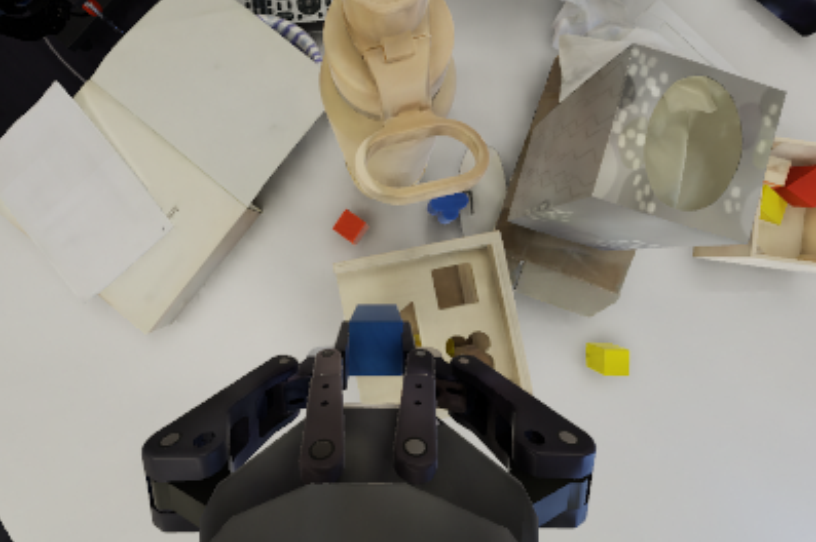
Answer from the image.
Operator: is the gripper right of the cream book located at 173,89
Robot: yes
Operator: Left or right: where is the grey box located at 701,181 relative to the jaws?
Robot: right
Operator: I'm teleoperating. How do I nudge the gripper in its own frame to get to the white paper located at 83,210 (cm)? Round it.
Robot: left 34 centimeters, up 7 centimeters, forward 18 centimeters
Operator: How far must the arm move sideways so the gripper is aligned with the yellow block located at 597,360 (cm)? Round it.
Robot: right 26 centimeters
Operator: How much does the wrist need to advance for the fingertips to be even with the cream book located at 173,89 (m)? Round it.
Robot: approx. 0.20 meters
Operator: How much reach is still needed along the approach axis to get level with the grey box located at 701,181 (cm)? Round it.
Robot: approx. 4 centimeters
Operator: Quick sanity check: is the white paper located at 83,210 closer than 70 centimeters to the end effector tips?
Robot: yes
